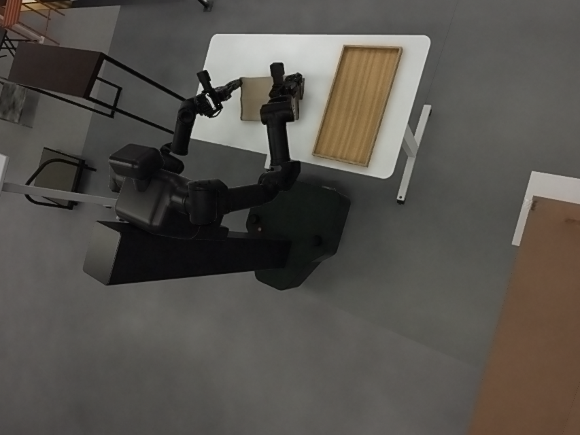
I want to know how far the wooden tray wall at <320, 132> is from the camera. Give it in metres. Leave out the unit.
1.45
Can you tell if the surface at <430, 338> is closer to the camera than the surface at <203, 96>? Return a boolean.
False
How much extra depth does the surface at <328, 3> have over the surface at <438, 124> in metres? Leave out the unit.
0.46
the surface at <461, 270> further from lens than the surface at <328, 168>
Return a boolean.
False
